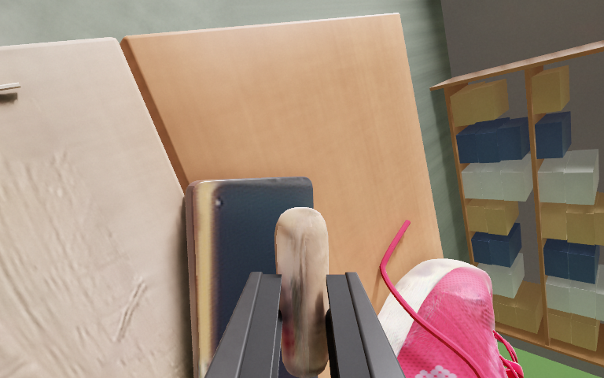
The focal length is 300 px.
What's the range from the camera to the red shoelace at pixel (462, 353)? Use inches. 7.6 in
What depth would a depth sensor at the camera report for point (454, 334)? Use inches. 8.9 in
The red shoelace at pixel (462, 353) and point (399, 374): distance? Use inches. 6.1 in
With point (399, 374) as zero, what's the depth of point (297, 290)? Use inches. 1.6 in
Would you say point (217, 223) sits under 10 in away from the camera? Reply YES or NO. YES
